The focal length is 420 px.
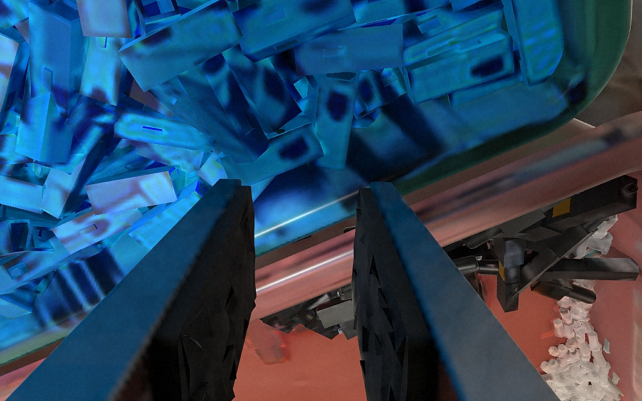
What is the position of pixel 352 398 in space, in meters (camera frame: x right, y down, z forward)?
(0.019, 0.120, 0.257)

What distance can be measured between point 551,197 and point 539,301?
0.136m

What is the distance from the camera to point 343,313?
7.11 inches

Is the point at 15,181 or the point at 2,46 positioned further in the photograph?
the point at 15,181

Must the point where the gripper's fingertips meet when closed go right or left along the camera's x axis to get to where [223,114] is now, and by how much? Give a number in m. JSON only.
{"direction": "left", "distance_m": 0.020}

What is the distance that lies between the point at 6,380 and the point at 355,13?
14.9cm

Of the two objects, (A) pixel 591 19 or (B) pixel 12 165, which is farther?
(B) pixel 12 165

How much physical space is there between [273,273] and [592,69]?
0.092 m

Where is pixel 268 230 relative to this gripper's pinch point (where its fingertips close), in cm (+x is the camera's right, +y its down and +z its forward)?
(-1.2, 0.0, 4.1)

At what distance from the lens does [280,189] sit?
0.412ft

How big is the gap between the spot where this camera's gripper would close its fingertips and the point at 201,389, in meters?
0.041

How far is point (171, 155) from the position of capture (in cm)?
12.7

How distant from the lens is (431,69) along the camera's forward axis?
0.106 metres

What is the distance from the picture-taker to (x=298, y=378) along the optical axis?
23.7 cm

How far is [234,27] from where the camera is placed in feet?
0.307

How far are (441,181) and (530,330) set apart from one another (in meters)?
0.144

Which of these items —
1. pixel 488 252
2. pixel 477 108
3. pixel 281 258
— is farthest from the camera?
pixel 488 252

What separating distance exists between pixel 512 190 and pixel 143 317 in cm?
8.9

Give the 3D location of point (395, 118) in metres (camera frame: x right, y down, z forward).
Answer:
(0.021, -0.024, 0.121)

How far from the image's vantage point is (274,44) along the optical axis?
0.095 m

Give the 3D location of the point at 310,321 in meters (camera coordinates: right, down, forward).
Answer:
(-0.005, 0.054, 0.190)

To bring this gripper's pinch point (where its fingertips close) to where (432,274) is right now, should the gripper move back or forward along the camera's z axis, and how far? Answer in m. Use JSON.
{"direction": "back", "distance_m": 0.035}

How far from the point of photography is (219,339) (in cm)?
5.0

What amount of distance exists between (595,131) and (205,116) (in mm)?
93

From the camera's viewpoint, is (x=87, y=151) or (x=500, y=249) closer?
(x=87, y=151)

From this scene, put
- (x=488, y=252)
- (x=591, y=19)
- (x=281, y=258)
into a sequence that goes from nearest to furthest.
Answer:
(x=591, y=19) → (x=281, y=258) → (x=488, y=252)

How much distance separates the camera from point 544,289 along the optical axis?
0.186 meters
